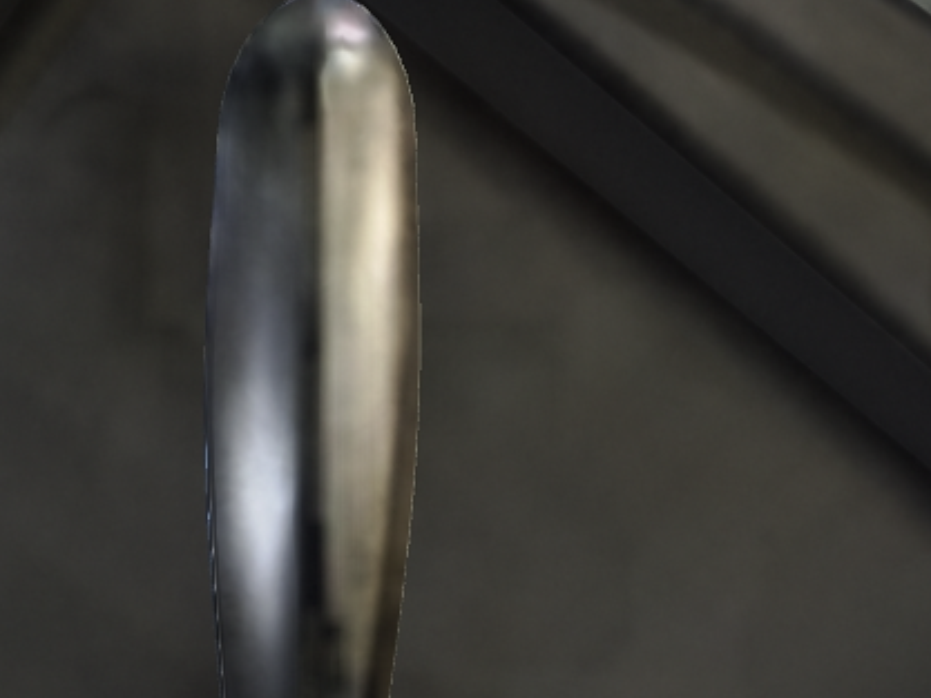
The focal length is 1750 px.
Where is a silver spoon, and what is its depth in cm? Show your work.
Pixel: (289, 478)
Edges: (210, 574), (406, 574)
Apparent size = 406 - 210 = 196 px
Real size ≈ 1.3 cm
Depth = focal length × real size / apparent size = 1750 × 1.3 / 196 = 11.6 cm
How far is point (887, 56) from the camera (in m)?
0.129
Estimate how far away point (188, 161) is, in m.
0.180
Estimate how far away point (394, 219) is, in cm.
10.4
